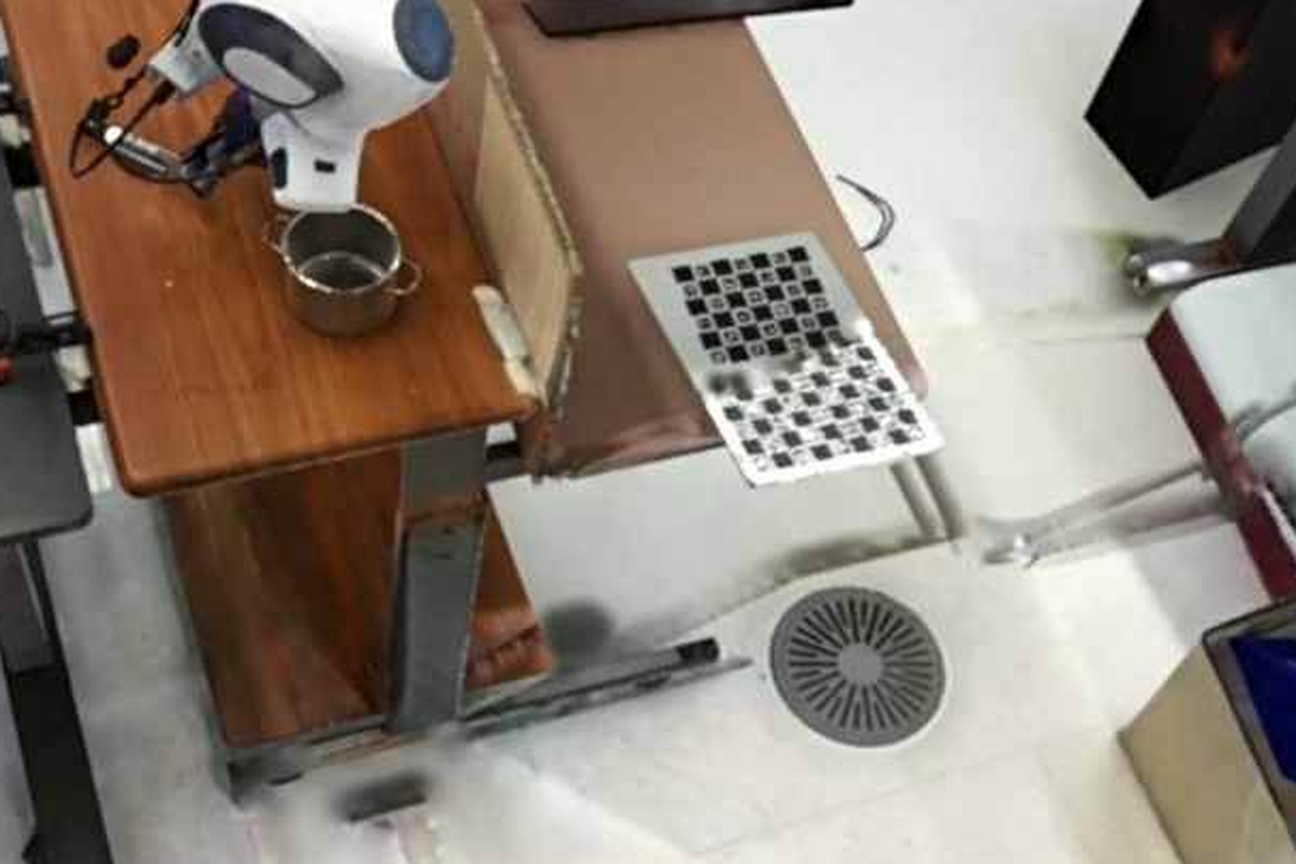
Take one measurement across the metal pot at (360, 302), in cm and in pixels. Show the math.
True span ~ 9.9 cm
Edges: (289, 288), (399, 243)
Span in the image = sqrt((399 - 289)**2 + (288 - 243)**2) = 119 px
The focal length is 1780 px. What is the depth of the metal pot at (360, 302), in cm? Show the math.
Distance = focal length * true span / span in the image = 1780 * 9.9 / 119 = 148.1 cm
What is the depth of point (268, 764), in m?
2.06
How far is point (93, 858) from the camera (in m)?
1.99
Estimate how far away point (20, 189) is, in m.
1.65
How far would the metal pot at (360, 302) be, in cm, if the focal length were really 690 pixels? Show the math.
Distance = focal length * true span / span in the image = 690 * 9.9 / 119 = 57.4 cm
